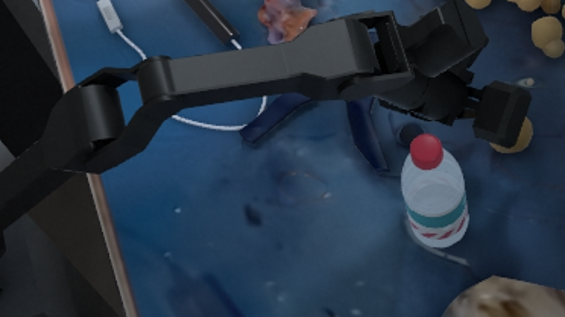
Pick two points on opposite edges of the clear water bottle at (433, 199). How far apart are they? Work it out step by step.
True size ~ 6.2 cm
Endpoints: (405, 205), (464, 193)
Size in the image = sqrt((464 - 405)**2 + (205 - 193)**2) = 60 px
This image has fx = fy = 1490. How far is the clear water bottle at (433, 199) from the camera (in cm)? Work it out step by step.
Depth = focal length * true size / size in the image = 1490 * 6.2 / 60 = 154.0 cm
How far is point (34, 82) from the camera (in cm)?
235.5
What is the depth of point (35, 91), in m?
2.38
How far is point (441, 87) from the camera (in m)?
1.52
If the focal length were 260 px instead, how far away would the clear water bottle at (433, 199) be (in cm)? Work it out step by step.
Depth = focal length * true size / size in the image = 260 * 6.2 / 60 = 26.9 cm
